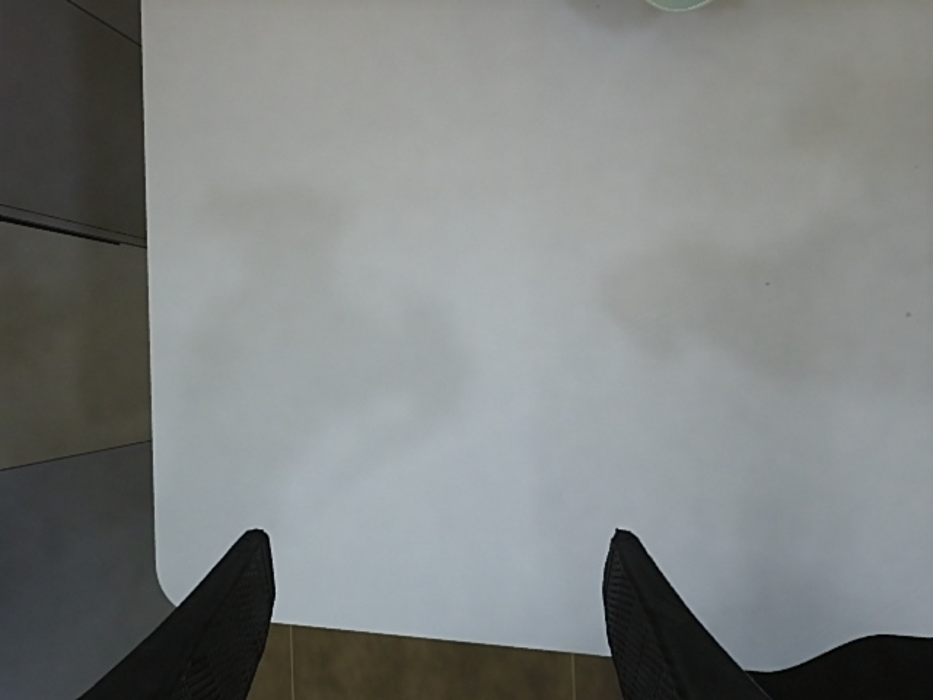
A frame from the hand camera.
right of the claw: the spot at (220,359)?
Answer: no
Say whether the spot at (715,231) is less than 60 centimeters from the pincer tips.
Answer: yes
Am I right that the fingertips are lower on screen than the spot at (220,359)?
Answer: yes
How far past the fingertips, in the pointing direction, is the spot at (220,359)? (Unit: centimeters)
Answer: 24.1 centimeters
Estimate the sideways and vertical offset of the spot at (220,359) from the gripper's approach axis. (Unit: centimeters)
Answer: left by 16.1 centimeters, down by 7.2 centimeters
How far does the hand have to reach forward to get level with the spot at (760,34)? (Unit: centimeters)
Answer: 24.1 centimeters
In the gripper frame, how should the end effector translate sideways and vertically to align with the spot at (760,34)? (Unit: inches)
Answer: right by 6.4 inches, up by 4.8 inches
